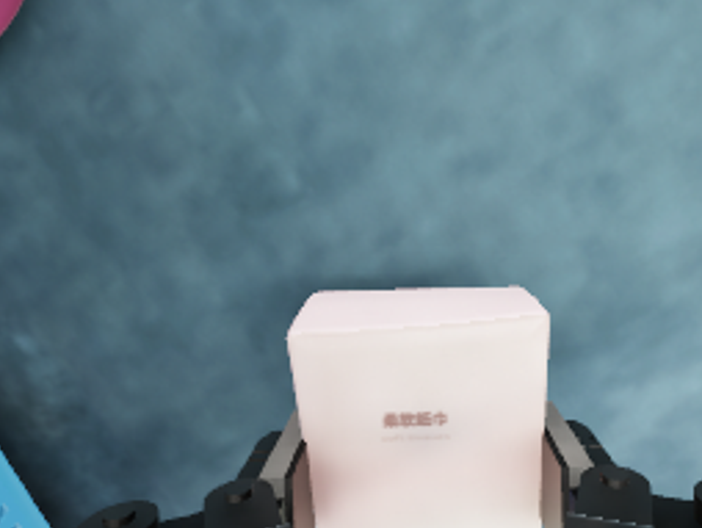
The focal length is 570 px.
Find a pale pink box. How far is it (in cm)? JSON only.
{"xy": [438, 465], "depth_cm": 12.6}
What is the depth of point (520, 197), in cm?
16.3
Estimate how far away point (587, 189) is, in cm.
16.3
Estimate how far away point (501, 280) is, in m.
0.171
